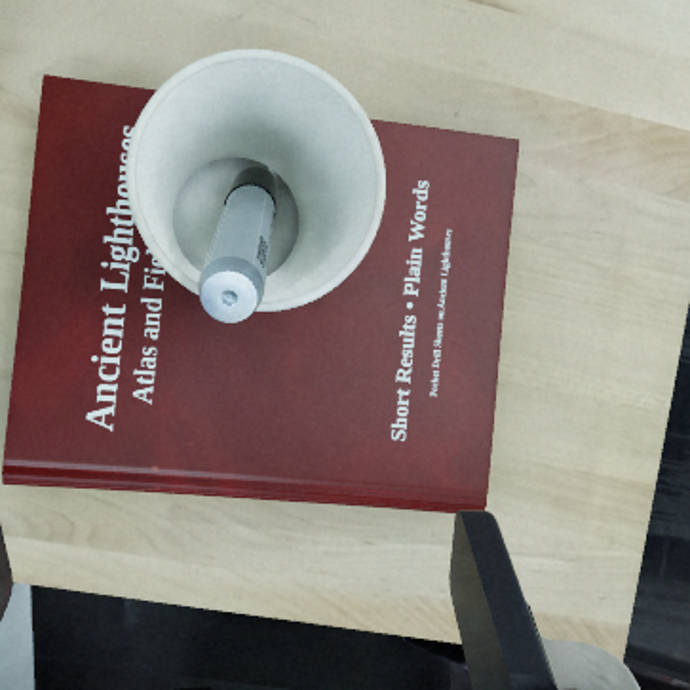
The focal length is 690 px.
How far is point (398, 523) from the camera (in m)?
0.393
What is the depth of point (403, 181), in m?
0.354
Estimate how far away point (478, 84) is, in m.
0.399
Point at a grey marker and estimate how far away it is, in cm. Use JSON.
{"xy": [234, 295], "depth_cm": 20.8}
